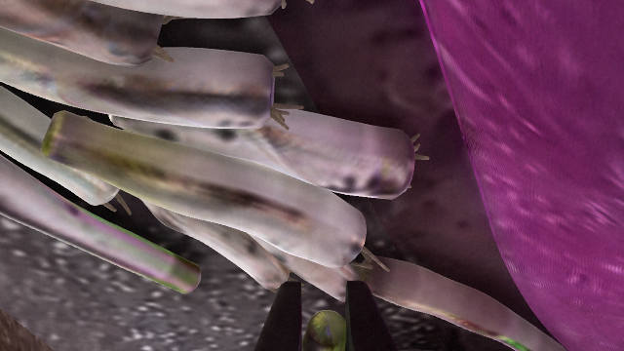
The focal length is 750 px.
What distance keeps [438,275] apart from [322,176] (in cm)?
5.3

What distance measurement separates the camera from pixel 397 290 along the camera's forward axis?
16.5 cm

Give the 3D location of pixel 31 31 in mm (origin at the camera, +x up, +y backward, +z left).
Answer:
(21, -107, 40)

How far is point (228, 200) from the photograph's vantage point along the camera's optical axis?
0.428ft

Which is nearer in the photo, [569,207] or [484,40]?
[484,40]

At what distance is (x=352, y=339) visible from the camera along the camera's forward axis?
0.358ft

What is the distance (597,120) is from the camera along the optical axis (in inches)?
3.43

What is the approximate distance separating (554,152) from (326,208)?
0.05 m

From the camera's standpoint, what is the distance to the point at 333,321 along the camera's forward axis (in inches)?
5.00

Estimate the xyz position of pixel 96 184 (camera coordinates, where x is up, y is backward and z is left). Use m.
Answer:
(-0.002, -0.139, 0.040)

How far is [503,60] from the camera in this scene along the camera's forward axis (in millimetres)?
97

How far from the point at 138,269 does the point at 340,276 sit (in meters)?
0.04

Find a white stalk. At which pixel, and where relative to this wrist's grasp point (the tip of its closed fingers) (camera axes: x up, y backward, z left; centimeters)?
(130, 249), offset (0.6, -2.9, 4.1)

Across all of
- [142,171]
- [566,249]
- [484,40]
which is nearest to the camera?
[484,40]

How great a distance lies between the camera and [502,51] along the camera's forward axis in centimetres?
9.5

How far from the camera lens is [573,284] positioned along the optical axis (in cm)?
15.7

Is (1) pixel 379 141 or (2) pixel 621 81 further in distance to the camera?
(1) pixel 379 141
